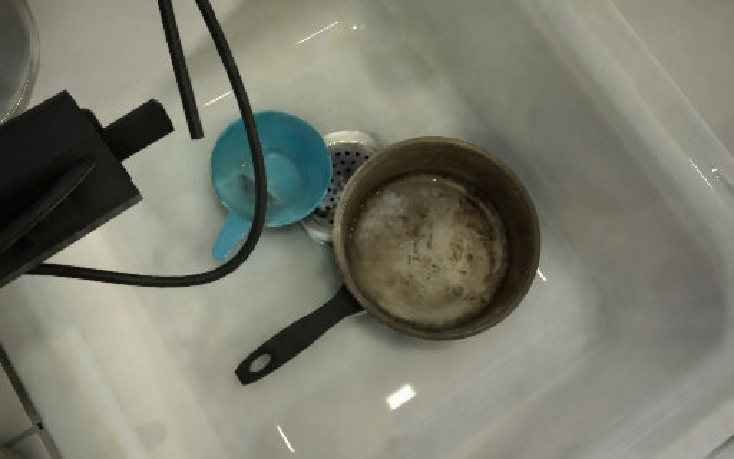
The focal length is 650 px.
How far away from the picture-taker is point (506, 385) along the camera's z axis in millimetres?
525

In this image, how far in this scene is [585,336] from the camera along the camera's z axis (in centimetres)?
53.3

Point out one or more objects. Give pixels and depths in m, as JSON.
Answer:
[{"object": "metal saucepan", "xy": [478, 240], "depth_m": 0.563}]

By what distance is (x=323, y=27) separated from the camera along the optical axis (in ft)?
1.947

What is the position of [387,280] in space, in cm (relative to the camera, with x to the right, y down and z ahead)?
(1.8, 4.3, 55.0)

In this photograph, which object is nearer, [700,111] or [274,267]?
[274,267]

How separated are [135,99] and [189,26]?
82mm

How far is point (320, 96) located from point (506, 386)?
29.9cm

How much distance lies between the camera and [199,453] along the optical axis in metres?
0.417

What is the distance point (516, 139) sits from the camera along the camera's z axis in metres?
0.546

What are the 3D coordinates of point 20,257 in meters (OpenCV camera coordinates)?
(-0.107, 0.009, 0.199)

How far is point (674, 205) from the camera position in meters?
0.433

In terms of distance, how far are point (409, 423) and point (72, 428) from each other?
271 mm

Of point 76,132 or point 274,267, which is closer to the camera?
point 76,132

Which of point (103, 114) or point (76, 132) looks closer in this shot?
point (76, 132)

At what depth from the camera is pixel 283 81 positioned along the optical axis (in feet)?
1.920

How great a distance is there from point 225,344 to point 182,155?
0.168 metres

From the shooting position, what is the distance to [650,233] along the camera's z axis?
46.6 centimetres
